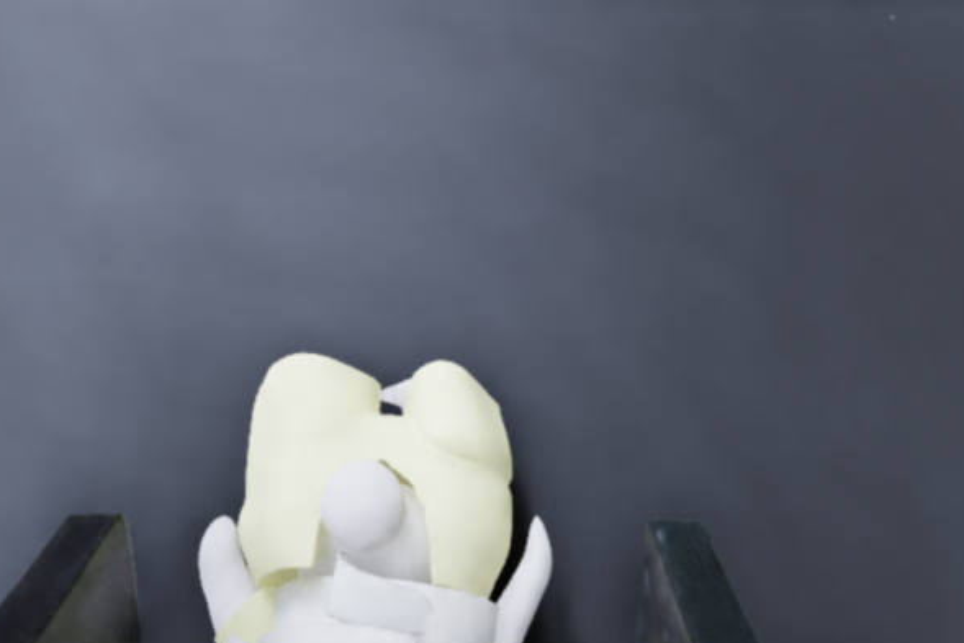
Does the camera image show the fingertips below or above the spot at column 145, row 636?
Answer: Above.
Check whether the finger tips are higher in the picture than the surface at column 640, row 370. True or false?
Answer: False.
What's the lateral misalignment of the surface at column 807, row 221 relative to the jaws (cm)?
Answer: Right by 7.7cm.
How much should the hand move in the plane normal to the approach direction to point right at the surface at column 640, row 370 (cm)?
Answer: Right by 4.2cm, then up by 1.0cm.
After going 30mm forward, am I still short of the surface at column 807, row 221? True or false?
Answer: True.
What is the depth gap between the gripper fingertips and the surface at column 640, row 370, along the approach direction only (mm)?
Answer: 39mm.
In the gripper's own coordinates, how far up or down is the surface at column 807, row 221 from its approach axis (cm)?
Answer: Up by 3.1cm.
